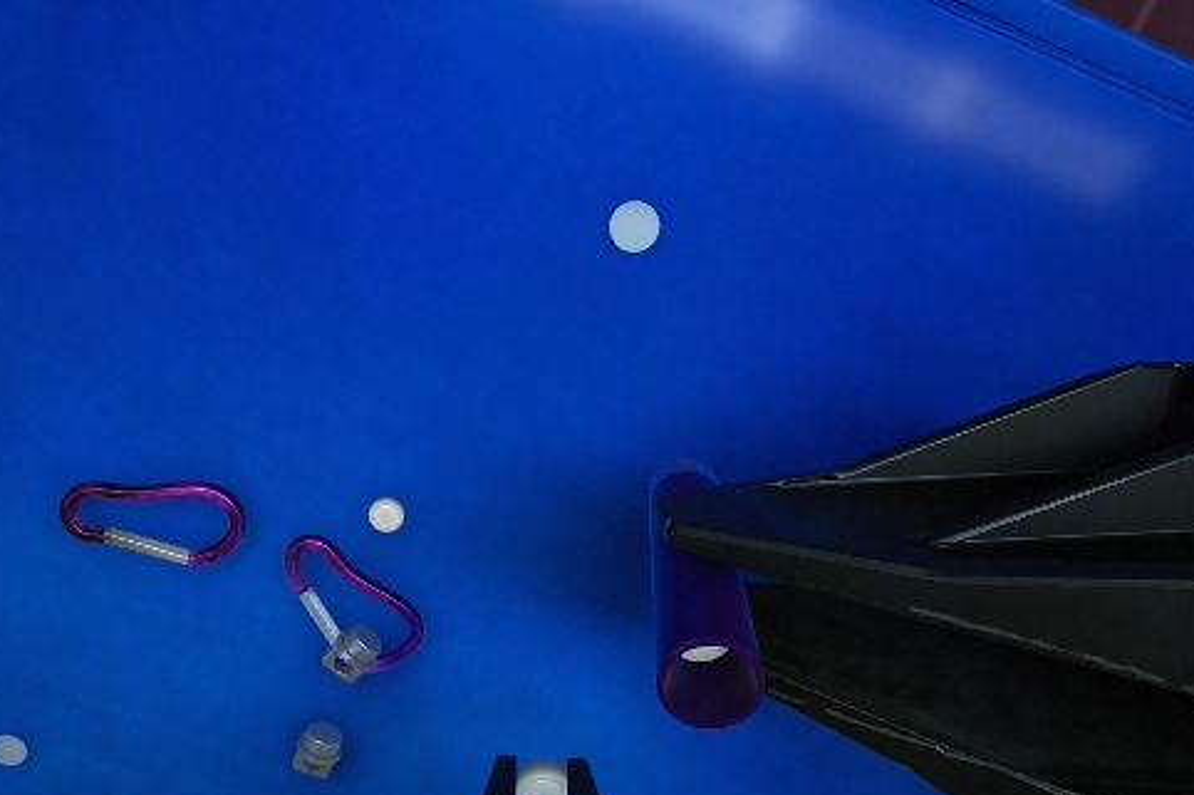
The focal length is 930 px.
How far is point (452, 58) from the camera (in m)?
0.212
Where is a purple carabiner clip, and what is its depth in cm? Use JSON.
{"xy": [73, 521], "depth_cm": 24.0}
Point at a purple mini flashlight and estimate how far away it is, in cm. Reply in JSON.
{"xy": [699, 697], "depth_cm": 11.7}
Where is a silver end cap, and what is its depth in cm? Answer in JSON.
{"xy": [323, 744], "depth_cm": 25.7}
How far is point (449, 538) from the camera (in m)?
0.251
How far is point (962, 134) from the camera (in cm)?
22.2
